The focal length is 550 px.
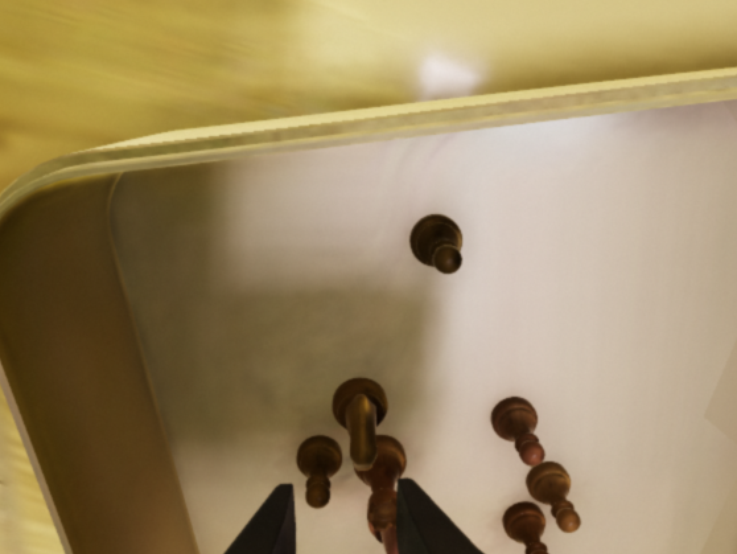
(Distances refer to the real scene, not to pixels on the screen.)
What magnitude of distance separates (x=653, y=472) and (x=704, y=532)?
0.110 feet

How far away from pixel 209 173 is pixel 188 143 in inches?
1.98

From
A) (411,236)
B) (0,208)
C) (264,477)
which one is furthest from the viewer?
(264,477)

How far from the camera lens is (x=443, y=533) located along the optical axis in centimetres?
8.2

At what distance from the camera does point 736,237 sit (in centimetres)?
14.6

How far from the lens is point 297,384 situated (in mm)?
152

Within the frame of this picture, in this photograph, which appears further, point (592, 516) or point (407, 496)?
point (592, 516)

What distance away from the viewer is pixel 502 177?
0.137 metres

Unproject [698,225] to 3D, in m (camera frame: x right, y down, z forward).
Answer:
(0.087, -0.014, 0.144)

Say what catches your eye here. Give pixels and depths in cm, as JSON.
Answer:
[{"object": "dark knight", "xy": [370, 409], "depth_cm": 13.8}, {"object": "dark pawn", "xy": [429, 230], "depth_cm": 13.3}]

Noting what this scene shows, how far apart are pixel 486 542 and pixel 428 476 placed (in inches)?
1.32

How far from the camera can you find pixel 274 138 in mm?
84

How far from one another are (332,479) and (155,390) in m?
0.057

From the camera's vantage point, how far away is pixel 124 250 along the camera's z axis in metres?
0.137

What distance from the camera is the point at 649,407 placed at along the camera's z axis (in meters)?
0.162

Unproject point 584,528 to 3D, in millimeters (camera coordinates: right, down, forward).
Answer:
(70, 81, 176)

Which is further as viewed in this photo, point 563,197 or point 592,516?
point 592,516

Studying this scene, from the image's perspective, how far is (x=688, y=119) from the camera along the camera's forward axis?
0.442 feet
